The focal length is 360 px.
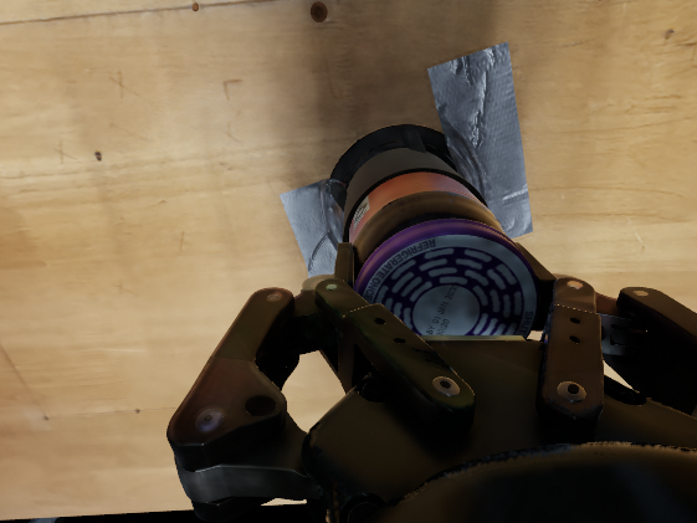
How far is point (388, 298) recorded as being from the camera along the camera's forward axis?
0.413 feet

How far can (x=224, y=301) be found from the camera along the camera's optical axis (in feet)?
0.95

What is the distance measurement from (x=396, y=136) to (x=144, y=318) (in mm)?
242

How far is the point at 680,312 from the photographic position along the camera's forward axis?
0.10 metres

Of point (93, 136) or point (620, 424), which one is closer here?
point (620, 424)

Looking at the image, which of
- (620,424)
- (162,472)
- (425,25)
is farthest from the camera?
(162,472)

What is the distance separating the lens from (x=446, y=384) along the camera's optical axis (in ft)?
0.25

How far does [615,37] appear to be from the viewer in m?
0.21

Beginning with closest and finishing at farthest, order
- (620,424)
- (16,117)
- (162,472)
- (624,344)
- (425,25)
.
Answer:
(620,424) < (624,344) < (425,25) < (16,117) < (162,472)

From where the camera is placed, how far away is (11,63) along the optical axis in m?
0.22

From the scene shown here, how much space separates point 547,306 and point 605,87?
0.17 m

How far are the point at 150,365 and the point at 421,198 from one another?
0.29 meters

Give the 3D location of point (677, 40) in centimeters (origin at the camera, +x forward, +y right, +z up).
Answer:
(20.7, 19.4, 13.0)

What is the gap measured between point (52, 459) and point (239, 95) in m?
0.40

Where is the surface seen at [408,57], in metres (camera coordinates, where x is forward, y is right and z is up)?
(0.214, 0.036, 0.121)

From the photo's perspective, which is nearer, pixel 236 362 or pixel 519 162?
pixel 236 362

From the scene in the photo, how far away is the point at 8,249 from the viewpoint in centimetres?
27.2

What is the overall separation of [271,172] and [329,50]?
83 millimetres

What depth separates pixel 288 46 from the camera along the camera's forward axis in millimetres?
212

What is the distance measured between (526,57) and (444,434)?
0.743 feet

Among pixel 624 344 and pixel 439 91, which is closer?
pixel 624 344

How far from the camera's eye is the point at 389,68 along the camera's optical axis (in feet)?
0.71

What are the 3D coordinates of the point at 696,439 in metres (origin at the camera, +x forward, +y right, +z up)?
(0.070, 0.068, -0.035)
